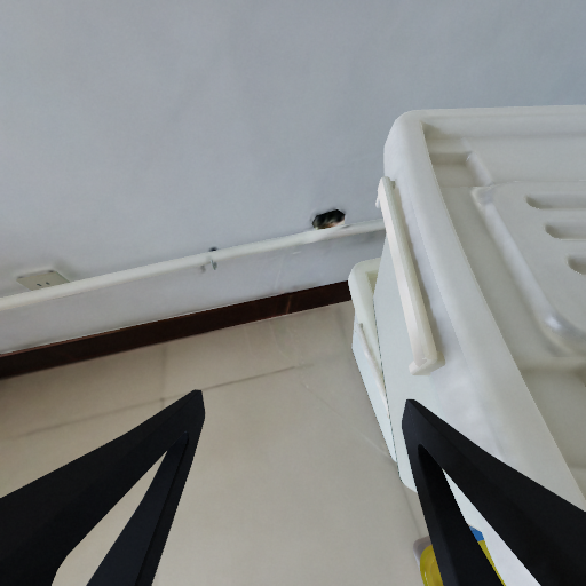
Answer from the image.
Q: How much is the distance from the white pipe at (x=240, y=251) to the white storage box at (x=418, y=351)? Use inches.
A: about 19.0 inches
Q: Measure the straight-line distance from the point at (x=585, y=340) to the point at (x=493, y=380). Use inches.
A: about 2.7 inches
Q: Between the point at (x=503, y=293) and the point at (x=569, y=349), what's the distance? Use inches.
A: about 1.7 inches
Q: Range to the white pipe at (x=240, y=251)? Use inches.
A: about 22.6 inches
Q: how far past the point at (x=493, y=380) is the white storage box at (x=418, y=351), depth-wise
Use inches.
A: about 0.8 inches
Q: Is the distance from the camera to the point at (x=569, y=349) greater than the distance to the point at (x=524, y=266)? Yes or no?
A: no
